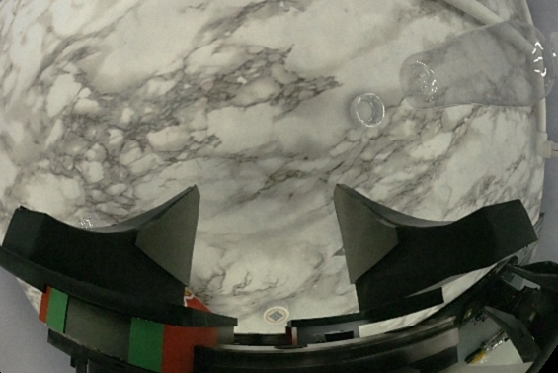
distance camera to the spot at pixel x=138, y=173 ... 197 mm
the clear bottle at x=499, y=53 distance from viewpoint ... 84 mm
the white bottle cap at x=362, y=110 z-depth ... 208 mm
the clear bottle at x=499, y=53 offset left or right of the jaws ... right 144 mm
the spot at pixel x=416, y=130 camera depth ... 219 mm
tool tip to the spot at pixel x=337, y=76 ... 129 mm
the white bottle cap at x=362, y=110 left/right of gripper ... right
